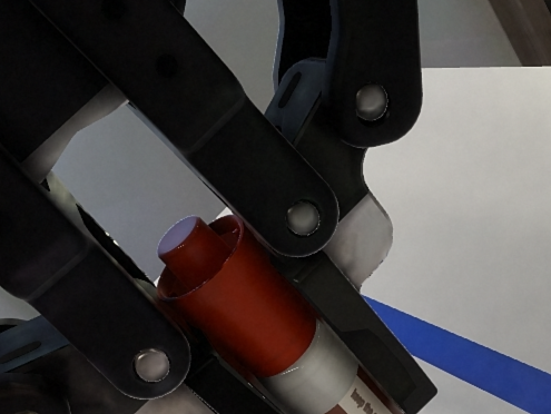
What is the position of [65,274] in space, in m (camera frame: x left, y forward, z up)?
(0.028, 0.100, -0.009)

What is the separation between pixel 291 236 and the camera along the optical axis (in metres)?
0.111

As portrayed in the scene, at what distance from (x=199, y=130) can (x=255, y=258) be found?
2.9cm

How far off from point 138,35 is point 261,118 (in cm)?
2.1

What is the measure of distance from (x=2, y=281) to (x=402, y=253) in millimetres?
457

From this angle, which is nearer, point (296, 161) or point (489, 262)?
point (296, 161)

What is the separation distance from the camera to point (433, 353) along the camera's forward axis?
443mm

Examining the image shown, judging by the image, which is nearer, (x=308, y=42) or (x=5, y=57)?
(x=5, y=57)

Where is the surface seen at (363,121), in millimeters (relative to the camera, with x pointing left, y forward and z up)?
(-13, 115, 12)

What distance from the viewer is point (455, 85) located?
668 mm

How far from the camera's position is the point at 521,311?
0.428 metres

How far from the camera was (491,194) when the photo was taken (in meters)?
0.524

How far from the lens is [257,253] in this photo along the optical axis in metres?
0.121

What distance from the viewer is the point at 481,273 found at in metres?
0.471

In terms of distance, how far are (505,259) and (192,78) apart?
0.403 m

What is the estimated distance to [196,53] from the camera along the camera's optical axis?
0.313 ft
